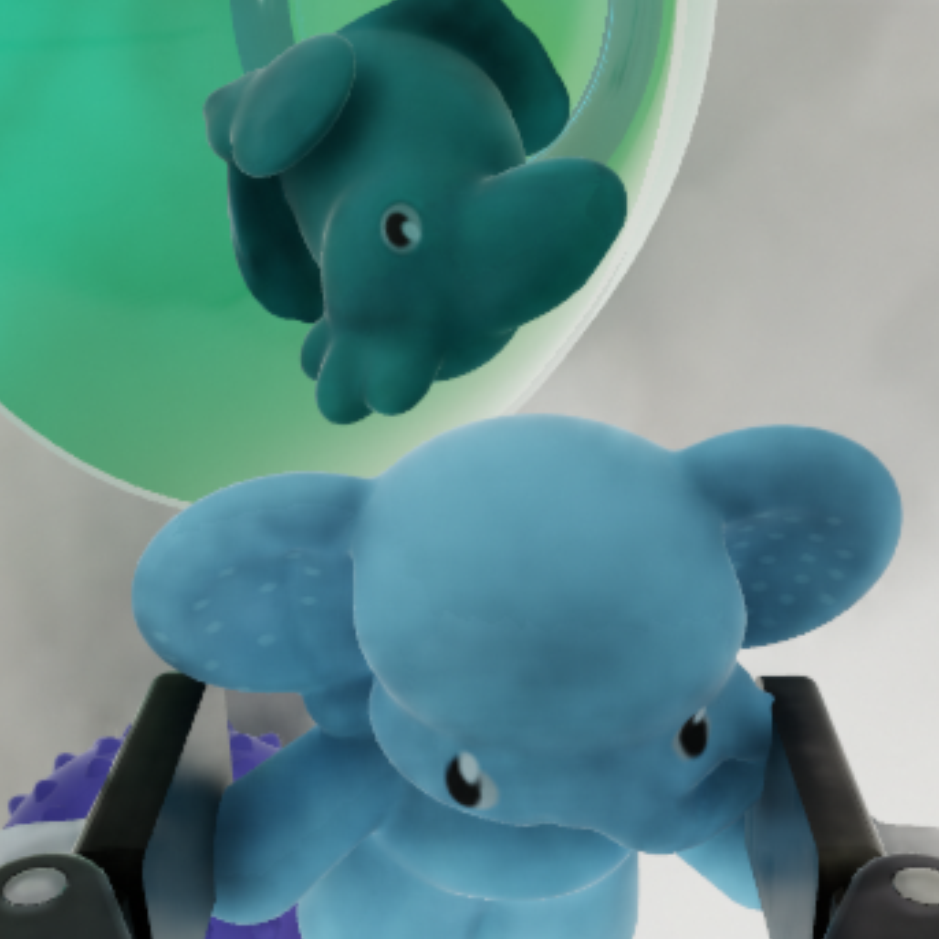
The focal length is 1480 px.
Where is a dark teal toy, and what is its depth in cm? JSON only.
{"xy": [370, 179], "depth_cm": 22.1}
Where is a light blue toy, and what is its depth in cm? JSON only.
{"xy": [502, 756], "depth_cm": 14.2}
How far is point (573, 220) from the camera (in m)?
0.211
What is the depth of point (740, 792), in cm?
15.7
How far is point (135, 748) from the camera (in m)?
0.146
